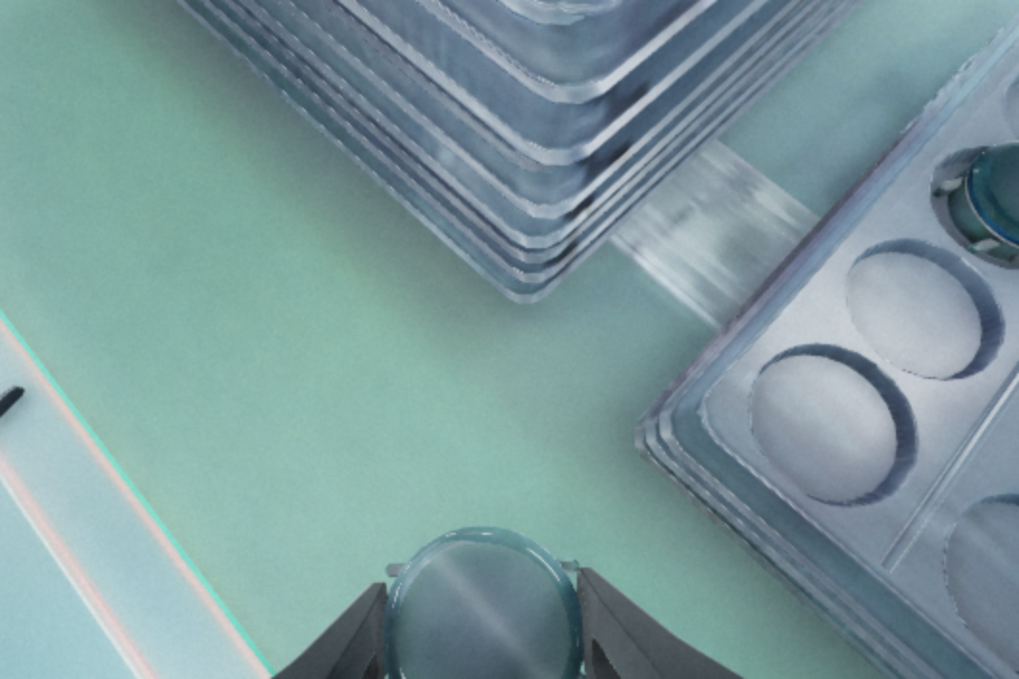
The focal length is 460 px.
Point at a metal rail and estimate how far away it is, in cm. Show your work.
Location: (720, 256)
Endpoints: (662, 286), (764, 175)
Size in the image = sqrt((764 - 662)^2 + (286 - 175)^2) = 151 px
True size: about 7.2 cm
Distance from the camera = focal length * true size / size in the image = 460 * 7.2 / 151 = 21.9 cm
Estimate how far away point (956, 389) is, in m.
0.145
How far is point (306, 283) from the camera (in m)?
0.226
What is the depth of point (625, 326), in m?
0.215
